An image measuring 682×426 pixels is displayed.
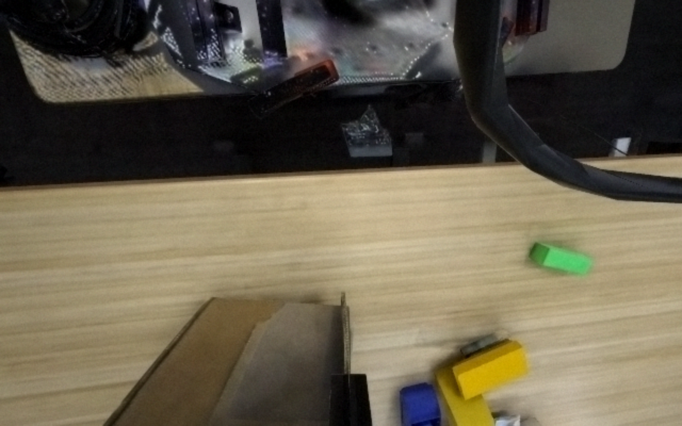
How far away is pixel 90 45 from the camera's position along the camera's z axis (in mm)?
265

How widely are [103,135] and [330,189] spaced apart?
3.822 feet

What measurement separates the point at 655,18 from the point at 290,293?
1820mm

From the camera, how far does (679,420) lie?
0.37m

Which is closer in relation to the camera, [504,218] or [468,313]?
[504,218]

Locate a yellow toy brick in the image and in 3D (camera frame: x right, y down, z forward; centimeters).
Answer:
[507, 356], at (14.6, 12.6, 25.8)

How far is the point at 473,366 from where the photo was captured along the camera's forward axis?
25.7 cm

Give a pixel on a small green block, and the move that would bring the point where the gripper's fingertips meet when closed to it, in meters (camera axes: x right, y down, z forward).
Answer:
[562,257], offset (0.186, -0.039, 0.127)

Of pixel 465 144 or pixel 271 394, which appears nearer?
pixel 271 394

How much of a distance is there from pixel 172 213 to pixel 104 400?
0.18 metres

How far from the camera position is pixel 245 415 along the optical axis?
0.13 metres

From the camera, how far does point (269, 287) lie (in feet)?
0.78

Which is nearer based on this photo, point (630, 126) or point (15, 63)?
point (15, 63)

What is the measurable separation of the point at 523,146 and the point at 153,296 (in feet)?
0.86

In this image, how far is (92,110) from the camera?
0.99 meters

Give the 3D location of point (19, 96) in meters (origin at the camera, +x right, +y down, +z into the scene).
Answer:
(-1.043, -0.379, 0.952)

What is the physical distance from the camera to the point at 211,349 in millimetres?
169

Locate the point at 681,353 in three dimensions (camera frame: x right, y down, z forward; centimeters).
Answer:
(38.8, 16.0, 33.4)

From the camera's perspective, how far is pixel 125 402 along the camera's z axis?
0.14 metres
